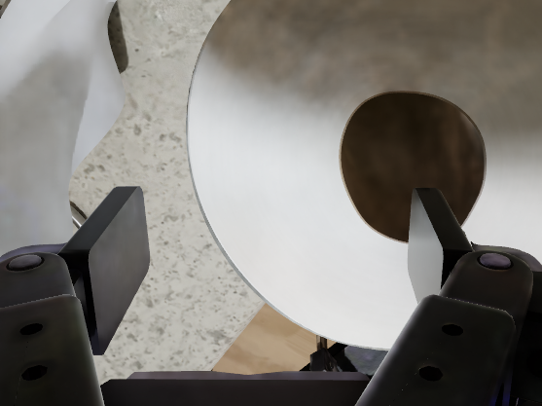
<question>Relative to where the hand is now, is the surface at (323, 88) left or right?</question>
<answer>right</answer>
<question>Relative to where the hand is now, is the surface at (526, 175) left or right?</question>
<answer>right</answer>
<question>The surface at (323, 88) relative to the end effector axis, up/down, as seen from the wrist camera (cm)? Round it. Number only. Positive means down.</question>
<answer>-3</answer>
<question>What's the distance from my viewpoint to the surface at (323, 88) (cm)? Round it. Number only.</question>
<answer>15</answer>
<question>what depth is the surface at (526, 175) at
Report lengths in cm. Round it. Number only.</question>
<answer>16</answer>
